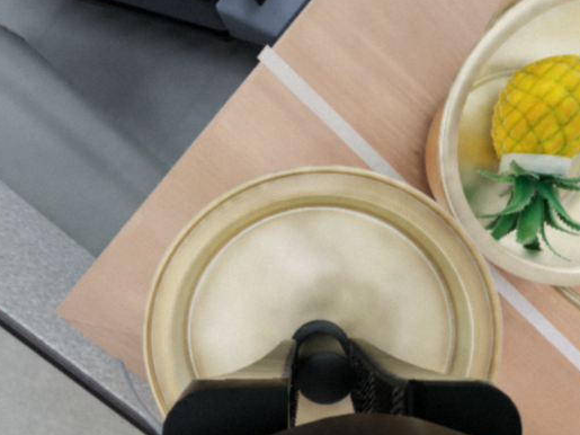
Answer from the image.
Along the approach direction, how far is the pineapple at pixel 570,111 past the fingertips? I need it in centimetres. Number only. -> 4.4
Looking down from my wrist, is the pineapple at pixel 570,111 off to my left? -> No
